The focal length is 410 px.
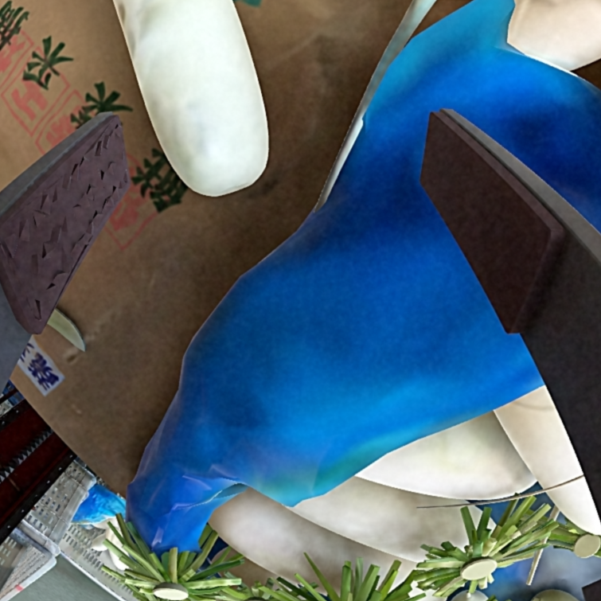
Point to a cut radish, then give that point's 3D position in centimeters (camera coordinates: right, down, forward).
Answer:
(505, 536), at (11.8, 13.6, 19.1)

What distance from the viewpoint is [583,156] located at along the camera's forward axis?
16.6 cm

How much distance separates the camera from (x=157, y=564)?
210 millimetres

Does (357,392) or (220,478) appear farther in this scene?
(220,478)

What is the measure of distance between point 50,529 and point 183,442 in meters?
0.865

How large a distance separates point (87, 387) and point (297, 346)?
202 mm

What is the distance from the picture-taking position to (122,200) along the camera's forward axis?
0.794ft

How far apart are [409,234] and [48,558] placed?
0.967 metres

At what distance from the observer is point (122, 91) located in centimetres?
22.3

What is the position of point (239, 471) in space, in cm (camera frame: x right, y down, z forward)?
(-2.7, 7.8, 17.5)

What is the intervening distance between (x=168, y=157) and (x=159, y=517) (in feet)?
0.648

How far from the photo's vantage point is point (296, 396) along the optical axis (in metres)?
0.156

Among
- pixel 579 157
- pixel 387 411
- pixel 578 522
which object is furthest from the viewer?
pixel 578 522

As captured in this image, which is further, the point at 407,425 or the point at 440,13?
the point at 440,13

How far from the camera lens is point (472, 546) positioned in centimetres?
19.4

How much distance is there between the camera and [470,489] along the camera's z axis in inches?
8.35

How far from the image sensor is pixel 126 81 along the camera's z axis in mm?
222

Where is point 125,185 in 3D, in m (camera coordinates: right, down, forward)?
(-0.042, -0.027, 0.090)
